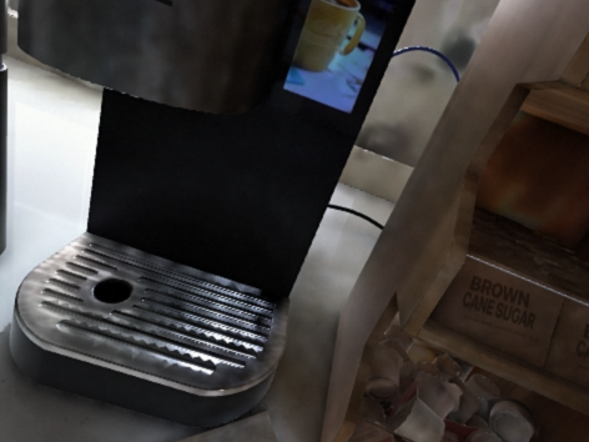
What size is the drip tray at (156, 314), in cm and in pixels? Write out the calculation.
Actual size ≈ 19.6 cm
Edge pixels: (25, 277), (279, 361)
Apparent size = √((279 - 25)² + (361 - 277)²) = 268 px
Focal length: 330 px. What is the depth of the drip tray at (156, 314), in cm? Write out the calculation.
Depth = focal length × actual size / apparent size = 330 × 19.6 / 268 = 24.1 cm
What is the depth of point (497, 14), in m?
0.26
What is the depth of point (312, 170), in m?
0.27
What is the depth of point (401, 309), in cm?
19.6
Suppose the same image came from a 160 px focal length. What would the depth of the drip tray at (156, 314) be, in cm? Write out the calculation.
Depth = focal length × actual size / apparent size = 160 × 19.6 / 268 = 11.7 cm
